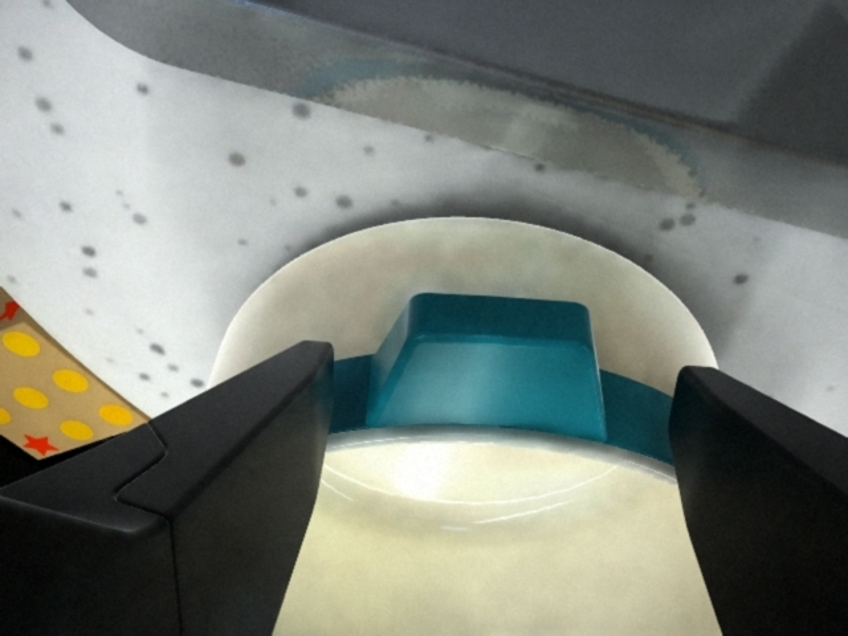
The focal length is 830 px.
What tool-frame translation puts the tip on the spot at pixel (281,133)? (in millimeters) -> Left by 40 millimetres, up by 23 millimetres and forward by 58 millimetres.
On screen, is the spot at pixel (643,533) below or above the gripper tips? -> Below.
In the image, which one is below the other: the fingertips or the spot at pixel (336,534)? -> The spot at pixel (336,534).
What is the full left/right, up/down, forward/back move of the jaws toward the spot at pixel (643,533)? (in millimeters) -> Right by 43 millimetres, down by 84 millimetres and forward by 77 millimetres.
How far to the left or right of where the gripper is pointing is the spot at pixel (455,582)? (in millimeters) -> Left by 6 millimetres.
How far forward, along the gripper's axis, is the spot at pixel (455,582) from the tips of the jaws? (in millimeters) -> Approx. 83 millimetres.
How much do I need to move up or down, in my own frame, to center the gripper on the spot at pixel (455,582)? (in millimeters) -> Down by 108 millimetres.
